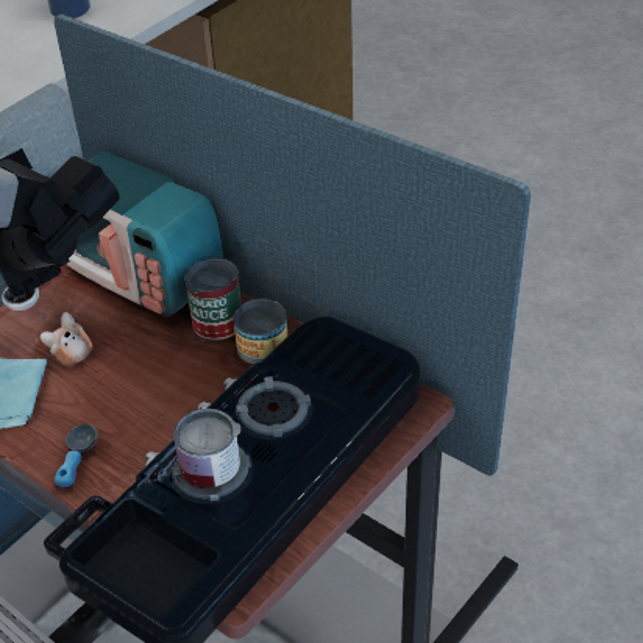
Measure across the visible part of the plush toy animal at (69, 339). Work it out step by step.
Actual size ~ 4.9 cm
Edge pixels: (53, 354), (82, 328)
Size in pixels = sqrt((82 - 53)**2 + (354 - 328)**2) = 39 px
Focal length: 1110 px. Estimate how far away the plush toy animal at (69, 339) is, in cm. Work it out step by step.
Distance = focal length * actual size / size in pixels = 1110 * 4.9 / 39 = 139.5 cm
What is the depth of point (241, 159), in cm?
131.7
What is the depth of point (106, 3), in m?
2.125
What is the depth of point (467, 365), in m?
1.271
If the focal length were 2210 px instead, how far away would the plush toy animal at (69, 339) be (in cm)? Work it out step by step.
Distance = focal length * actual size / size in pixels = 2210 * 4.9 / 39 = 277.7 cm
